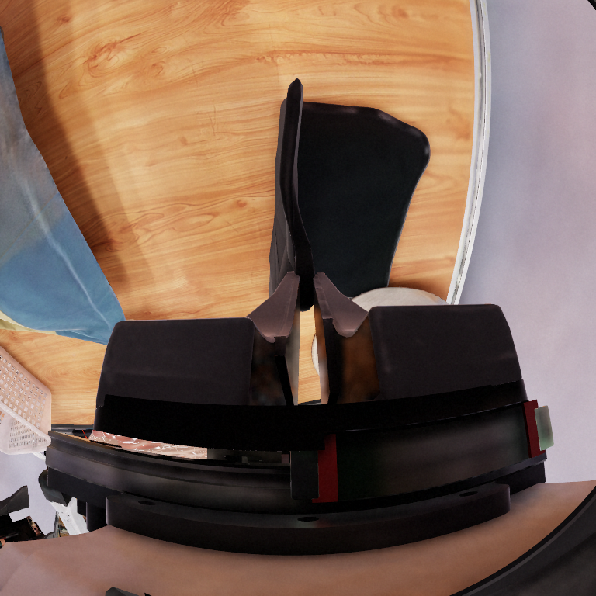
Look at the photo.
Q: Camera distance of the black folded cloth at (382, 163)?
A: 26 centimetres
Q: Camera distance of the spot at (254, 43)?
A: 18 centimetres
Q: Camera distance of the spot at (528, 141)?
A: 23 centimetres
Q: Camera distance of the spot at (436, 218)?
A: 31 centimetres
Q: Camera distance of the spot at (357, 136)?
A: 24 centimetres
